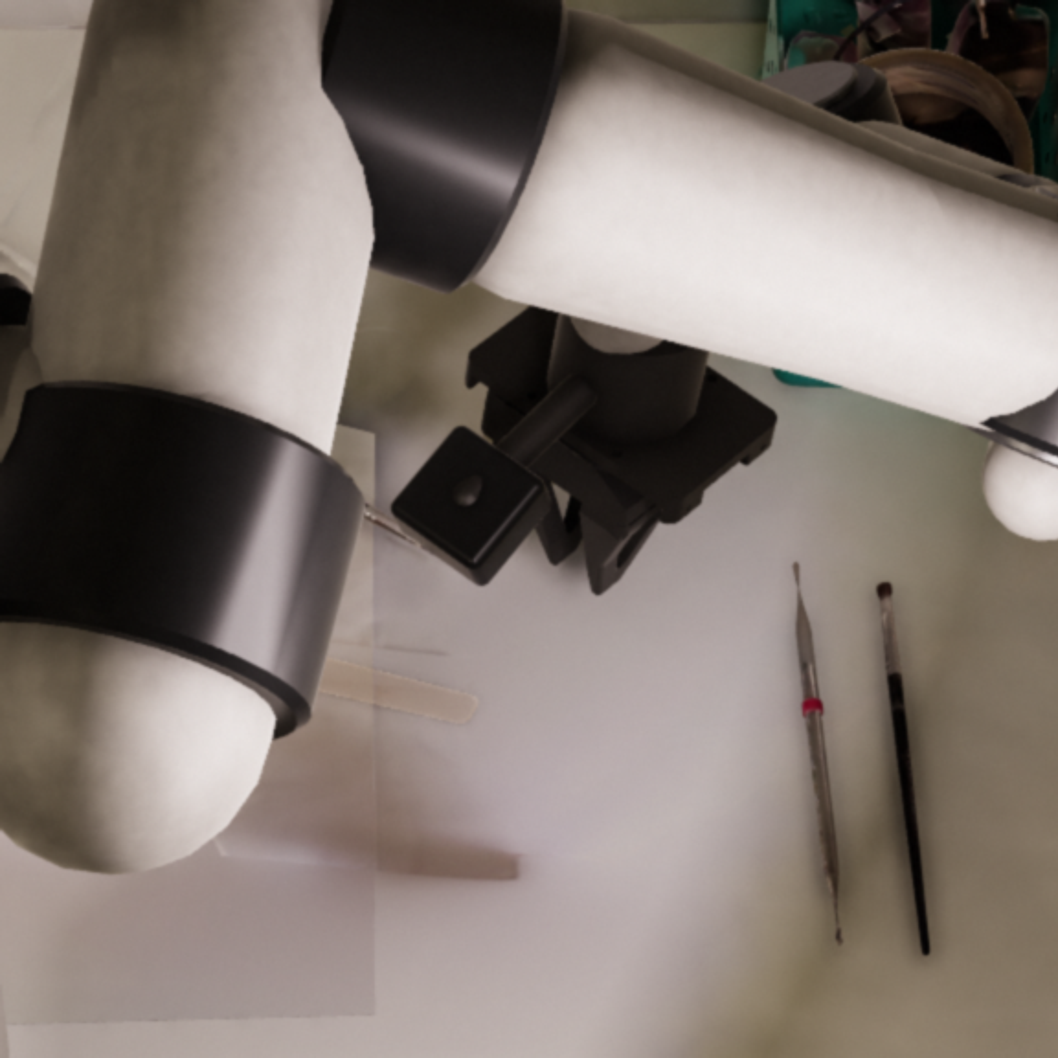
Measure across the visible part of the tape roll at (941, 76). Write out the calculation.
Actual size: about 6.8 cm
Edges: (888, 51), (1030, 137)
Apparent size = sqrt((1030 - 888)^2 + (137 - 51)^2) = 166 px
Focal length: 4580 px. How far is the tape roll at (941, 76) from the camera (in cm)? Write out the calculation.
Depth = focal length * actual size / apparent size = 4580 * 6.8 / 166 = 187.6 cm
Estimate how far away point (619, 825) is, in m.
1.750
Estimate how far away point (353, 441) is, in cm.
185.1
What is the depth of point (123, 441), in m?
1.110
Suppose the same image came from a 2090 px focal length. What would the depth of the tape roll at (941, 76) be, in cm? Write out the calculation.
Depth = focal length * actual size / apparent size = 2090 * 6.8 / 166 = 85.6 cm
